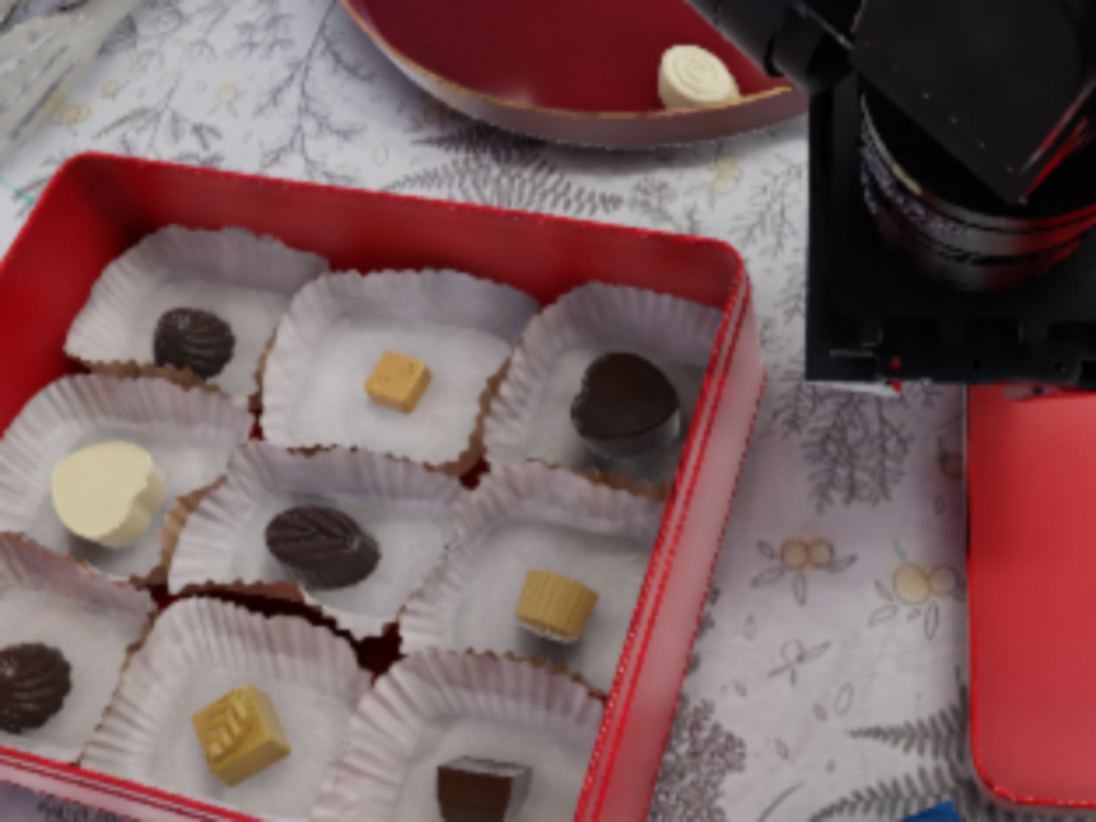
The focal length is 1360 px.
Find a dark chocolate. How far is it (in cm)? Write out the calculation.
Pixel: (621, 393)
Edge pixels: (570, 405), (679, 405)
Size in pixels = 679 − 570 = 109 px
True size ≈ 3.5 cm
Depth = focal length × true size ÷ size in pixels = 1360 × 3.5 ÷ 109 = 43.7 cm
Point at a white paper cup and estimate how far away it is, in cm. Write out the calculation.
Pixel: (173, 438)
Edge pixels: (78, 562), (144, 378)
Size in pixels = √((144 − 78)² + (562 − 378)²) = 195 px
True size ≈ 6.6 cm
Depth = focal length × true size ÷ size in pixels = 1360 × 6.6 ÷ 195 = 46.0 cm
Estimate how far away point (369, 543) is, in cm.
43.6
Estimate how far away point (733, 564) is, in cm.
42.6
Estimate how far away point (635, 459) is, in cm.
44.8
